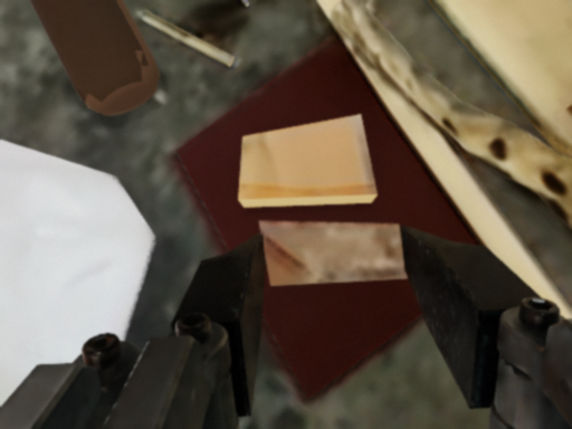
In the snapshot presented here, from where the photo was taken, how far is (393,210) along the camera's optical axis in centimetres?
17.5

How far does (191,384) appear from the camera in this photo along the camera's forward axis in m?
0.05

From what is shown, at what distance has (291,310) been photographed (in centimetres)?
17.0

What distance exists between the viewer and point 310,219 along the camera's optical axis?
17.5 cm

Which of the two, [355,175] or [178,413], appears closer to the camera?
[178,413]

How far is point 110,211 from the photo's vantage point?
18.0 cm

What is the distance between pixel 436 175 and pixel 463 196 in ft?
0.04

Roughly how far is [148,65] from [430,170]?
122 millimetres

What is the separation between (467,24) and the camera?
182mm

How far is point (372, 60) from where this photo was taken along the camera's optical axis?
16.9 cm

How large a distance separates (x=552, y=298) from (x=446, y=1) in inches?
5.12

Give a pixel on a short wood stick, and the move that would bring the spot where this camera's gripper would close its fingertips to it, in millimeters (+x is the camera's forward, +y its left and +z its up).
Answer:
(206,49), offset (56, 49, 80)

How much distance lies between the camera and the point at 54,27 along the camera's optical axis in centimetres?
17.2

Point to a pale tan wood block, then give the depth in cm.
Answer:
(336, 151), 16.2 cm

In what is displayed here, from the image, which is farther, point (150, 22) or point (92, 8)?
point (150, 22)

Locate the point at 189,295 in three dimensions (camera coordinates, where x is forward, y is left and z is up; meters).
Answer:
(0.082, 0.019, -0.016)

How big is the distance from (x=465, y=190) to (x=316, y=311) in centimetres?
7.6

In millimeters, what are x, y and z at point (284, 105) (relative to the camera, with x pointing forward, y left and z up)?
(184, 1, 47)

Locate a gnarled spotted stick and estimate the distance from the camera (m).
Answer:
(489, 136), 0.160 m

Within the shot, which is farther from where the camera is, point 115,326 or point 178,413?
point 115,326
